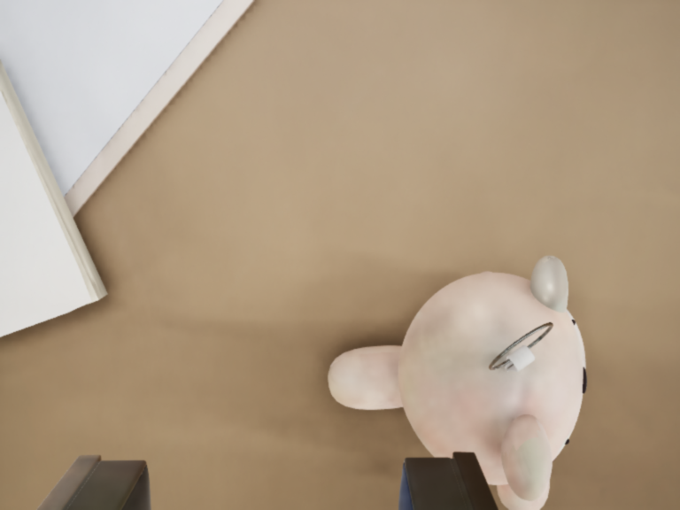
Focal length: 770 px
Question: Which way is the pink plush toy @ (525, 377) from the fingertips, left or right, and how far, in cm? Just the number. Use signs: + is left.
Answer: -7.5

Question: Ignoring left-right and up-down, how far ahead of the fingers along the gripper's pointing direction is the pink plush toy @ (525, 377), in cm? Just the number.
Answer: 8.3

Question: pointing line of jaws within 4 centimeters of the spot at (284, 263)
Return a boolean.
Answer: true

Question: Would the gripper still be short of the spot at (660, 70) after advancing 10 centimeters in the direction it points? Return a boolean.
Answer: true

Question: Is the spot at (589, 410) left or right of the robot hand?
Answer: right

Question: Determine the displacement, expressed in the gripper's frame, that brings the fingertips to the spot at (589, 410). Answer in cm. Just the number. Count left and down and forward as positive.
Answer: [-12.7, 4.7, 17.1]

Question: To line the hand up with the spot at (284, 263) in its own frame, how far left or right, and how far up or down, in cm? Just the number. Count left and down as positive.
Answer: [1.0, -2.1]

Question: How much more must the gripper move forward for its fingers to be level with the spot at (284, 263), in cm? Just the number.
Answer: 16.9

